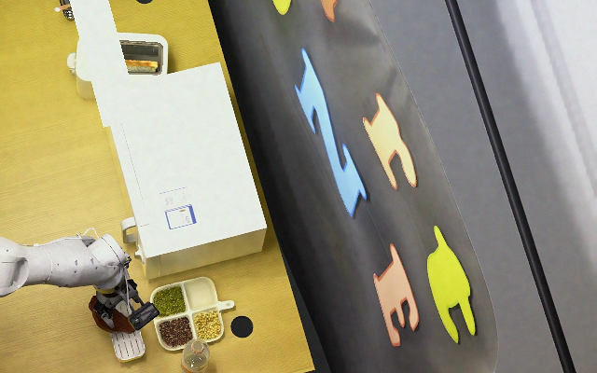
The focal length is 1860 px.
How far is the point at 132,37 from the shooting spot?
4565 mm

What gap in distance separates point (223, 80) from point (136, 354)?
0.70 m

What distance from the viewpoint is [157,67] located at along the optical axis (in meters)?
4.53

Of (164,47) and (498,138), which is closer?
(498,138)

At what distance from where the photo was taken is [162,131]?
4411mm

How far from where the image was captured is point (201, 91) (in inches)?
175.03

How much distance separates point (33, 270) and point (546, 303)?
1.18 m

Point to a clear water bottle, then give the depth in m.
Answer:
(190, 357), 4.347 m

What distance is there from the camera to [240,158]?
4.41 metres

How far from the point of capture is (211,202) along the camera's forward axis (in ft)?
14.35

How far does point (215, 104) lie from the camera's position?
4440mm

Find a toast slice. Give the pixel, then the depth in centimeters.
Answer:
(153,67), 452.7 centimeters

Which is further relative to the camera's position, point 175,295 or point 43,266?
point 175,295

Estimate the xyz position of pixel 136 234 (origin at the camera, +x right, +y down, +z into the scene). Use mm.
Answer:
(-386, 115, 4447)

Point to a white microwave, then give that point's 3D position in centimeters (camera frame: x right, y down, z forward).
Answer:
[159, 152], at (-32.9, -8.0, 439.7)

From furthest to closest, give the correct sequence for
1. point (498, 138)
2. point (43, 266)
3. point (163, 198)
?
point (163, 198) > point (43, 266) > point (498, 138)

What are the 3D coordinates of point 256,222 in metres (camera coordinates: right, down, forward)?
(-0.100, 0.084, 4.372)

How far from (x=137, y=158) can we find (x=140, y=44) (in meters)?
0.33

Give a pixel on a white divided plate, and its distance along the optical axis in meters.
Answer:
(201, 294), 4.571 meters

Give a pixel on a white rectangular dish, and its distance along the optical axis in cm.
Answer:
(141, 344), 452.1 cm

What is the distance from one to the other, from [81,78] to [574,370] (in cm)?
169.8

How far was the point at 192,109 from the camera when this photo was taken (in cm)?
443.2
